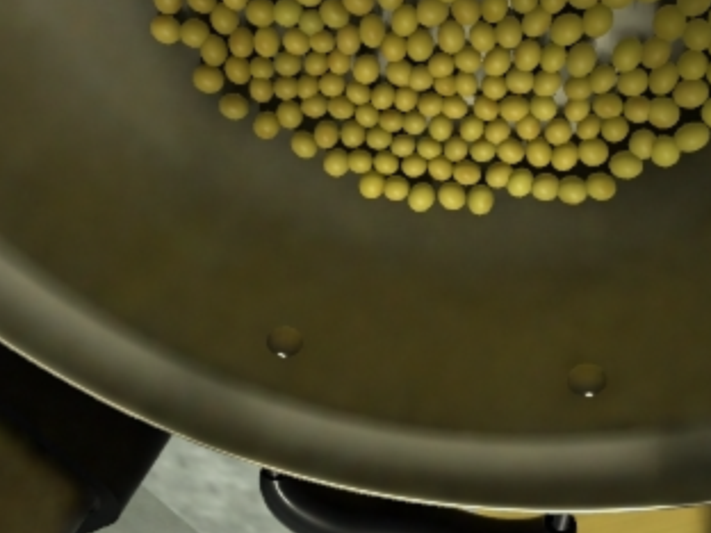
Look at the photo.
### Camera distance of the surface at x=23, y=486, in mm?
It's about 240 mm away.

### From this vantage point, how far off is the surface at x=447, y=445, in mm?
Looks like 141 mm.

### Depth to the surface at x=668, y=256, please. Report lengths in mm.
The depth is 152 mm.

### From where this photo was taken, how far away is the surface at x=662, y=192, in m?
About 0.158 m from the camera.

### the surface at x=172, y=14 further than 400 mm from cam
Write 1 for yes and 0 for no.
0

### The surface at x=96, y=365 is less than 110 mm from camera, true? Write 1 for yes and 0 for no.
0

